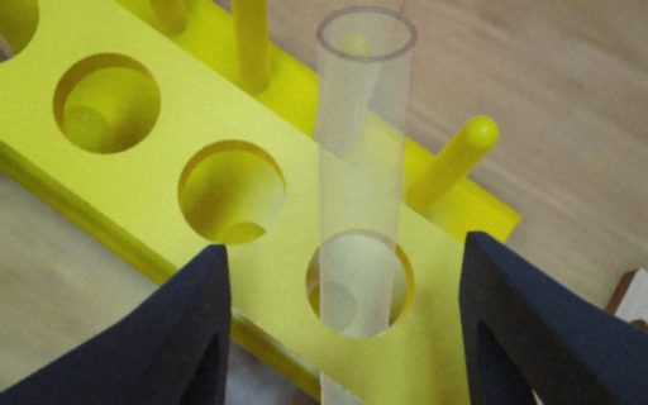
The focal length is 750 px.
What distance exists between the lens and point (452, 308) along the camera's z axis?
0.500ft

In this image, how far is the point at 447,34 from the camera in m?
0.260

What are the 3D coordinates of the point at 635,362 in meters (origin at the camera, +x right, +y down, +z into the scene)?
(0.029, 0.015, 0.070)

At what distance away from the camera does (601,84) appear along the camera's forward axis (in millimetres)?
260

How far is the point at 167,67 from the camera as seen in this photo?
15.9 cm

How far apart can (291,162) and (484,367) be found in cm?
6.5

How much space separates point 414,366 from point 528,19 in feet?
0.522

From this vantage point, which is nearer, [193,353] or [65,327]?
[193,353]

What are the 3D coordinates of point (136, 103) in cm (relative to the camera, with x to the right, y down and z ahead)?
(-6.0, -3.2, 24.0)

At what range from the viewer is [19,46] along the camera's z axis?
0.242m

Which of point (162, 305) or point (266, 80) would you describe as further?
point (266, 80)

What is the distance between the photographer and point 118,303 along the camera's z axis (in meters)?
0.235

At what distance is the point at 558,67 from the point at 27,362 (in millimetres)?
200

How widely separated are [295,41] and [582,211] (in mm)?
113

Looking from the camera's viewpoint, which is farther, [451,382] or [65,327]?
[65,327]

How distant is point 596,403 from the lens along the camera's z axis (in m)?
0.067

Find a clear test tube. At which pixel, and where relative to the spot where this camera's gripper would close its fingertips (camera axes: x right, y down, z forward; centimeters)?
(360, 157), offset (0.2, -1.8, -0.2)

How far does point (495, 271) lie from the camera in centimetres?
9.9
